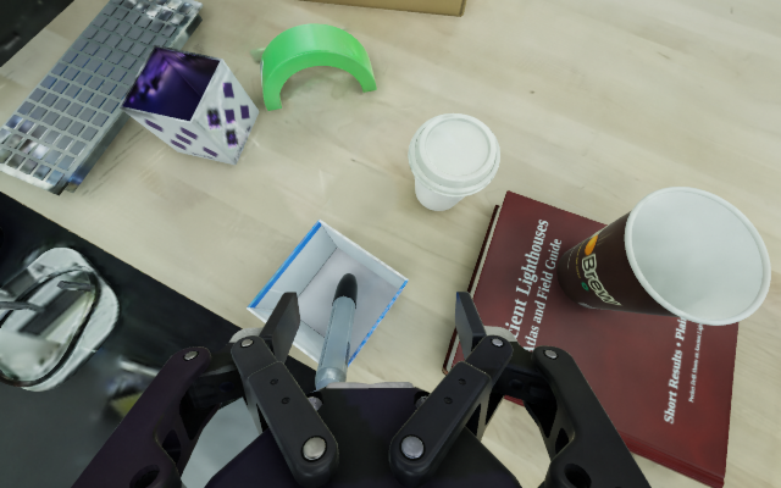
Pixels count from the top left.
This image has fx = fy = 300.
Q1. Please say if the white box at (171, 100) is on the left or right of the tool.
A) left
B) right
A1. A) left

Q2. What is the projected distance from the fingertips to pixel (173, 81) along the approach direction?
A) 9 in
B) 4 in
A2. A) 9 in

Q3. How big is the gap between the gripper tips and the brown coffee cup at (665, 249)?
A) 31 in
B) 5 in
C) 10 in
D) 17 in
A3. C) 10 in

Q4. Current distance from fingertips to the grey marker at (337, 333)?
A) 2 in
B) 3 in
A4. B) 3 in

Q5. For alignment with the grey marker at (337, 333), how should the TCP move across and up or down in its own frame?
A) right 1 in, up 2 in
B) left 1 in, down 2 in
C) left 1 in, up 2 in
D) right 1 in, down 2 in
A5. B) left 1 in, down 2 in

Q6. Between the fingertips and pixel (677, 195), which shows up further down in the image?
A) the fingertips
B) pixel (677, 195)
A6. A) the fingertips

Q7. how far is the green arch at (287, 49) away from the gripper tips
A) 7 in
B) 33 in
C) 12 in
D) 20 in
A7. C) 12 in

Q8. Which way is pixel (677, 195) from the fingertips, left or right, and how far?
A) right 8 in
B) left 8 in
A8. A) right 8 in

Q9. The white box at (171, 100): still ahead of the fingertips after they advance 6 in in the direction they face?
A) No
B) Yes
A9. B) Yes

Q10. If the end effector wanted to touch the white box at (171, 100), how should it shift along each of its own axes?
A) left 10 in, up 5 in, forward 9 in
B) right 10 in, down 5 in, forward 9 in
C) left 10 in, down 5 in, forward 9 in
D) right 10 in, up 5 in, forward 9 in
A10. A) left 10 in, up 5 in, forward 9 in

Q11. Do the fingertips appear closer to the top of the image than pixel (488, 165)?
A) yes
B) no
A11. B) no

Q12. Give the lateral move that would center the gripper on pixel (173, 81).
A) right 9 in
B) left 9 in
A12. B) left 9 in

